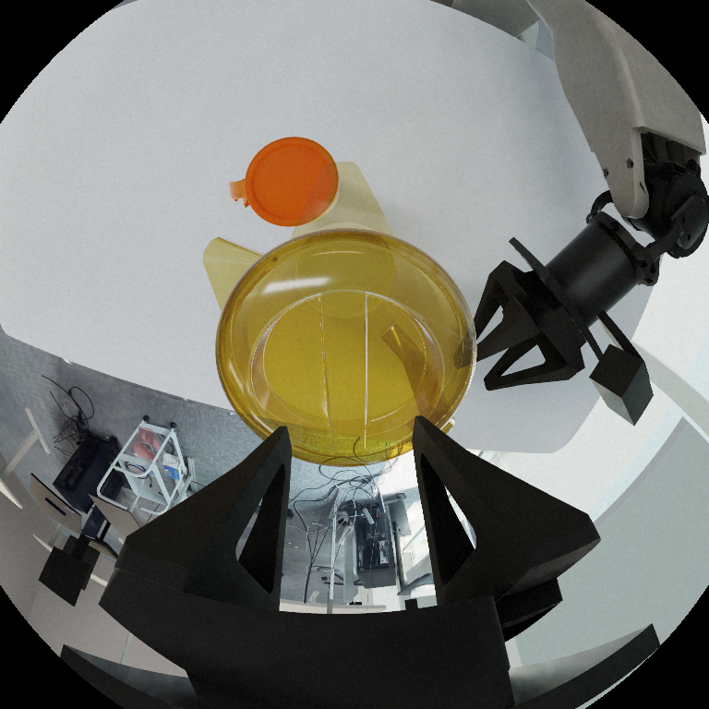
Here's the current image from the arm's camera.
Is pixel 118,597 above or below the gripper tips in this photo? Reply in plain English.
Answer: Pixel 118,597 appears below the gripper tips in the photo.
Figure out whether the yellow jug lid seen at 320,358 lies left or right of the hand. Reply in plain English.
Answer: Measured against the claw, the yellow jug lid seen at 320,358 lies left.
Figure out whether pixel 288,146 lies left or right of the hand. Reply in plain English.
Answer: Measured against the claw, pixel 288,146 lies left.
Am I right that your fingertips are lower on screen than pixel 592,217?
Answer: Yep.
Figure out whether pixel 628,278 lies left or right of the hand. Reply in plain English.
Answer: Measured against the claw, pixel 628,278 lies right.
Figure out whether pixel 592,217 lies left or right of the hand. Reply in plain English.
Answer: Measured against the claw, pixel 592,217 lies right.
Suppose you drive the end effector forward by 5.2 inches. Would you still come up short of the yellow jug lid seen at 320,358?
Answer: nope
